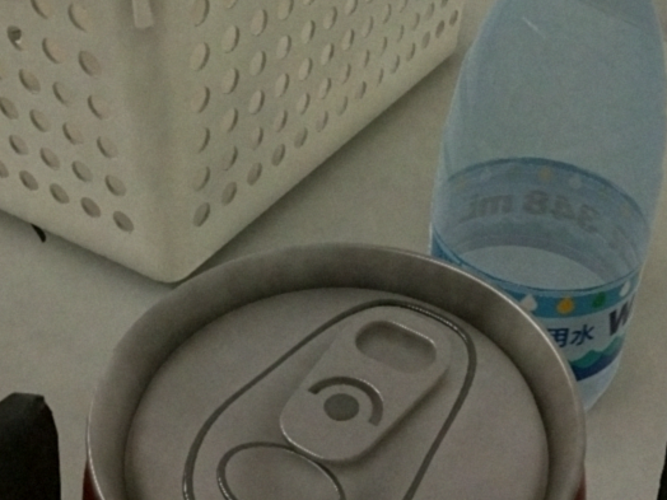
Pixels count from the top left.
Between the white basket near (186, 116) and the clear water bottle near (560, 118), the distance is 0.127 meters.
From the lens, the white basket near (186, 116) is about 0.299 meters away.
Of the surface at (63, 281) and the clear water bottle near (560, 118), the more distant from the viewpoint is the surface at (63, 281).
